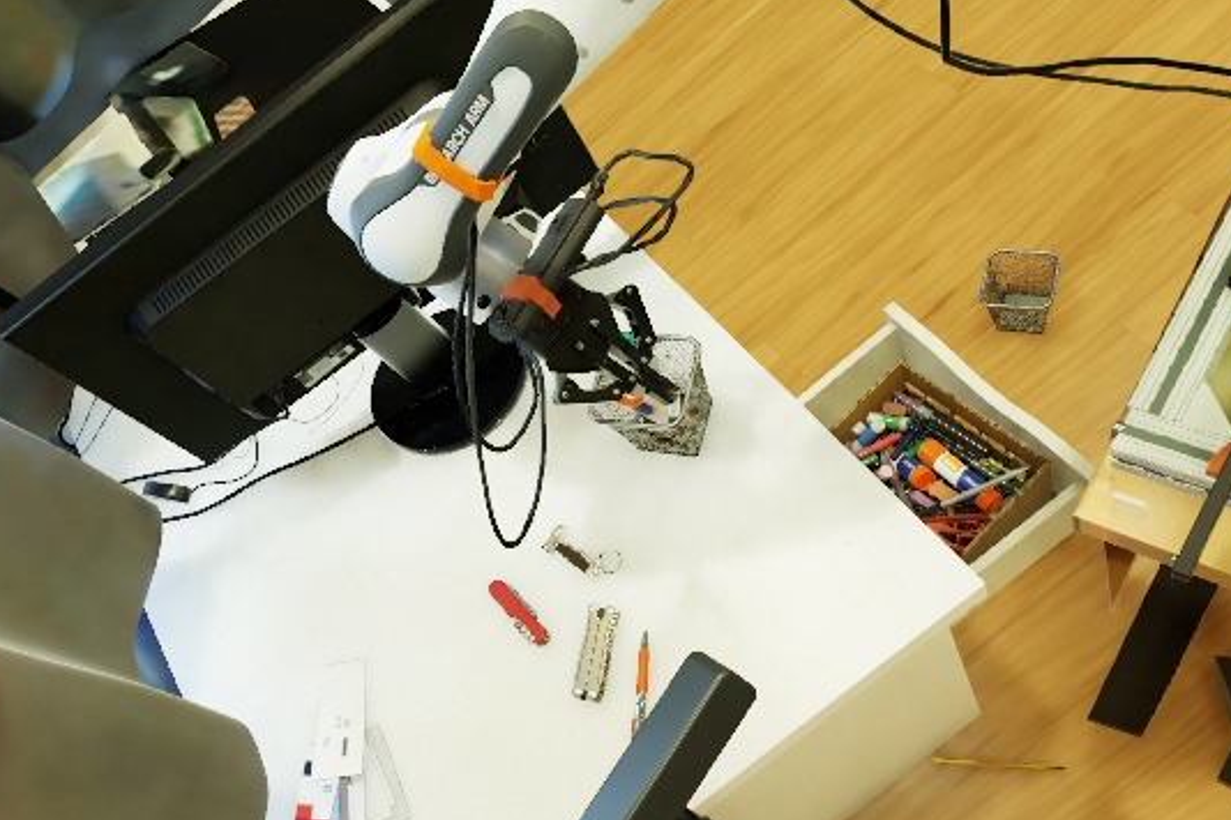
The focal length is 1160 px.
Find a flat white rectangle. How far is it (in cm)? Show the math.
Pixel: (349, 758)
Opposite edges: (336, 778), (343, 661)
Apparent size = √((343 - 336)² + (778 - 661)²) = 117 px
Real size ≈ 12.7 cm
Depth = focal length × real size / apparent size = 1160 × 12.7 / 117 = 125.9 cm
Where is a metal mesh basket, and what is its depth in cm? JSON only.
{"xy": [697, 406], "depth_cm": 115.6}
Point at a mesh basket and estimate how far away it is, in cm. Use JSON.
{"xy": [1017, 319], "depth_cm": 178.7}
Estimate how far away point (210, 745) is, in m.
1.03
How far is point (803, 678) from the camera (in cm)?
105.4
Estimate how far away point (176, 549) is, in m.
1.46
